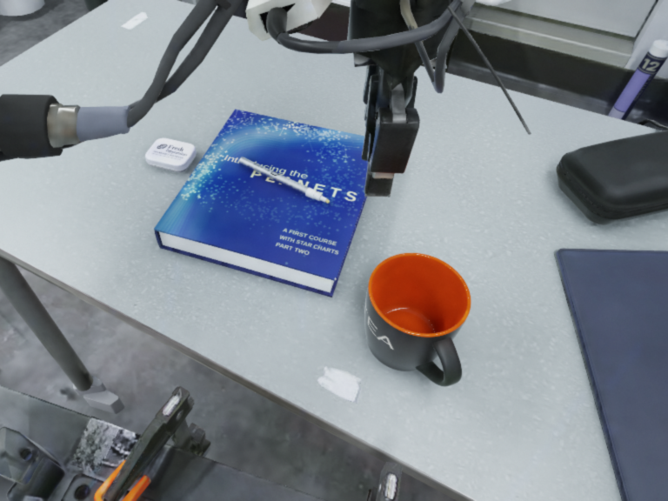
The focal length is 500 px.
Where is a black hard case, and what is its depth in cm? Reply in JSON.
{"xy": [597, 183], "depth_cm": 57.1}
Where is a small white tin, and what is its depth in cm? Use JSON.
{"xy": [163, 153], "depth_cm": 66.4}
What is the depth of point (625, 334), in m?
0.49
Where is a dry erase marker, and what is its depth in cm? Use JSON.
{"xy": [259, 168], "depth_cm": 60.2}
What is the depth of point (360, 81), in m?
0.79
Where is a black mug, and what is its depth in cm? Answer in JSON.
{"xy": [399, 339], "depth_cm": 42.4}
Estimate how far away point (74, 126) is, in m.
0.17
